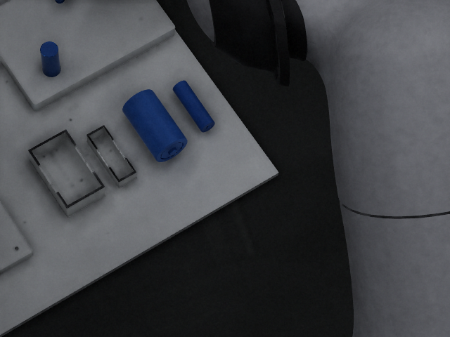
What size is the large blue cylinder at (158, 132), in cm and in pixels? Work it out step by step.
Actual size: about 6.5 cm
Edge pixels: (133, 95), (175, 155)
Size in pixels = sqrt((175 - 133)^2 + (155 - 95)^2) = 73 px
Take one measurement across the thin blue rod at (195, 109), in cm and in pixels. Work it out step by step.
Actual size: about 5.2 cm
Edge pixels: (177, 82), (209, 129)
Size in pixels = sqrt((209 - 177)^2 + (129 - 82)^2) = 57 px
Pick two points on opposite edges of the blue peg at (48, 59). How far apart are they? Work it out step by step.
Actual size: about 1.5 cm
Edge pixels: (41, 60), (58, 58)
Size in pixels = sqrt((58 - 41)^2 + (60 - 58)^2) = 17 px
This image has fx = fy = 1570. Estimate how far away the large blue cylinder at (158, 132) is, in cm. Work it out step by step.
Distance = focal length * actual size / size in pixels = 1570 * 6.5 / 73 = 139.8 cm
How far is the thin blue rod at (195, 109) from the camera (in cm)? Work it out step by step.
Distance = focal length * actual size / size in pixels = 1570 * 5.2 / 57 = 143.2 cm
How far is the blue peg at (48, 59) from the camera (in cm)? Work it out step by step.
Distance = focal length * actual size / size in pixels = 1570 * 1.5 / 17 = 138.5 cm
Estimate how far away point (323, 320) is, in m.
1.35
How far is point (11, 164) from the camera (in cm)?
139.0
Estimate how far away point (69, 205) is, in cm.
135.4
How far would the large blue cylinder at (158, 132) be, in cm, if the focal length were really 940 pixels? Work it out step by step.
Distance = focal length * actual size / size in pixels = 940 * 6.5 / 73 = 83.7 cm
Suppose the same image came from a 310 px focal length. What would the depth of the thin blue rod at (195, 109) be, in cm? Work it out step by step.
Distance = focal length * actual size / size in pixels = 310 * 5.2 / 57 = 28.3 cm
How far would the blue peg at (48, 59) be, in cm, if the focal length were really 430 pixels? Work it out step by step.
Distance = focal length * actual size / size in pixels = 430 * 1.5 / 17 = 37.9 cm
